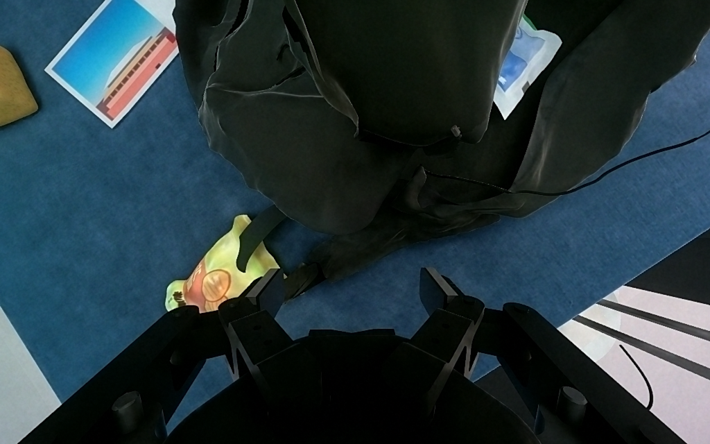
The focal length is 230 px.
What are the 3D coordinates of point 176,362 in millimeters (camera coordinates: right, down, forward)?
(-70, 55, 90)

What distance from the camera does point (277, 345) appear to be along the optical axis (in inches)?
2.65

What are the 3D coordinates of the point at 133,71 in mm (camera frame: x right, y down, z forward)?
(-217, -147, 226)

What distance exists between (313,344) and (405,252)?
0.160 meters

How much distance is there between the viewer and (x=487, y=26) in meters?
0.084

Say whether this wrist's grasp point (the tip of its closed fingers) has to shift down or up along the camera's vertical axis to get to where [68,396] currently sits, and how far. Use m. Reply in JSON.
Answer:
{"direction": "down", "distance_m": 0.133}

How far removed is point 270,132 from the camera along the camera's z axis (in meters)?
0.145

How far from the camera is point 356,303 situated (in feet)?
0.730

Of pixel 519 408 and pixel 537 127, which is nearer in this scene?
pixel 537 127

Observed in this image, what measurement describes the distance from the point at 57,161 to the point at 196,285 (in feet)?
0.651

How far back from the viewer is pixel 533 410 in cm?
7.5

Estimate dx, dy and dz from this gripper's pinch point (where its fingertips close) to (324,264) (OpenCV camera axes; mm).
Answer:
(-25, 0, 46)

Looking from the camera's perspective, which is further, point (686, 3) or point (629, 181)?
point (629, 181)

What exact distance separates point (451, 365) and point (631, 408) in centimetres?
4.0

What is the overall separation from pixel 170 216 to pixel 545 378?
289 mm

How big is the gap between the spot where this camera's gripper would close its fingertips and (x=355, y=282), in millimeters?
75

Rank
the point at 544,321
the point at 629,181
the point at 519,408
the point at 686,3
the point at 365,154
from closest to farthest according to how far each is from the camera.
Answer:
the point at 544,321
the point at 365,154
the point at 686,3
the point at 629,181
the point at 519,408

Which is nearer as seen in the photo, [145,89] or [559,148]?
[559,148]

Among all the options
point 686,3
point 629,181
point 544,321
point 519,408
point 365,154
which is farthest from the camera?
point 519,408

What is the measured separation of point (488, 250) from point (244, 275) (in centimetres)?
22.7

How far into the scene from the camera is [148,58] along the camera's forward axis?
226 millimetres

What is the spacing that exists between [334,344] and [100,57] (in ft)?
1.147

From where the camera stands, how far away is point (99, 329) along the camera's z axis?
22.5cm

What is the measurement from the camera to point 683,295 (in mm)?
420

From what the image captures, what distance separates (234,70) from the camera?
0.180 m

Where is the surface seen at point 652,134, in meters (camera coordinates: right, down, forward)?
(0.286, -0.084, 0.222)

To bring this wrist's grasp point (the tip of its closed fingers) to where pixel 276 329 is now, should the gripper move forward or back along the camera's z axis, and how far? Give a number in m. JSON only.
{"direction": "back", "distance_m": 0.076}
